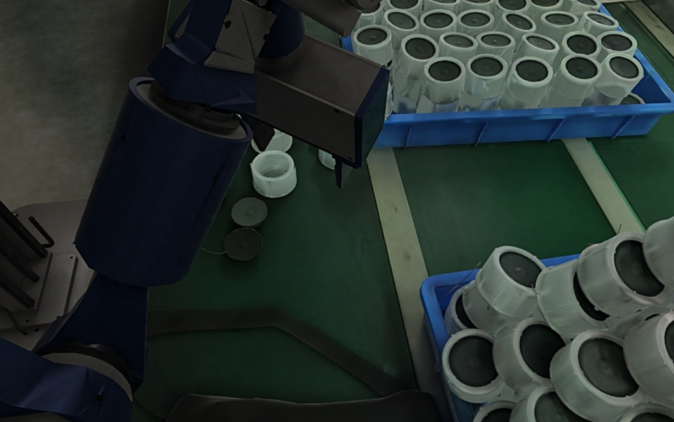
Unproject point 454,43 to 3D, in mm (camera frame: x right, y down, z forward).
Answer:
(192, -273, 743)

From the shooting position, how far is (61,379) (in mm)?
234

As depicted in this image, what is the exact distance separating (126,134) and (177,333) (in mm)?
426

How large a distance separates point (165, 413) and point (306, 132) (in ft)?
1.180

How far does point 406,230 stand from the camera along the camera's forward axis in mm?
671

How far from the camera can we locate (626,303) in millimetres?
357

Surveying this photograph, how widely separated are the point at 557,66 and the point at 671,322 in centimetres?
56.4

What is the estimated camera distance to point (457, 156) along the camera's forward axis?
0.770 meters

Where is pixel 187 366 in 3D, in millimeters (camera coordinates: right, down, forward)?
(-178, 185, 551)

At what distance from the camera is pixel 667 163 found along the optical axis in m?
0.773

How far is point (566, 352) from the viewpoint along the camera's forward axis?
0.369m

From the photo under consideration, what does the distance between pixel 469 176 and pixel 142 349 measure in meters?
0.590

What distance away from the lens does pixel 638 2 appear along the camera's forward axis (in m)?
1.090

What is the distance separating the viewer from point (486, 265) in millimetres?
455

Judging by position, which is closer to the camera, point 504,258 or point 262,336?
point 504,258

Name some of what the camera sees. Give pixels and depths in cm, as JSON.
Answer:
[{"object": "blue tray", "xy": [435, 132], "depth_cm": 74.9}, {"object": "cup", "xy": [617, 285], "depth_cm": 35.4}]

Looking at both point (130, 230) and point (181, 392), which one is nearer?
point (130, 230)

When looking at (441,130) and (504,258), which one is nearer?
(504,258)
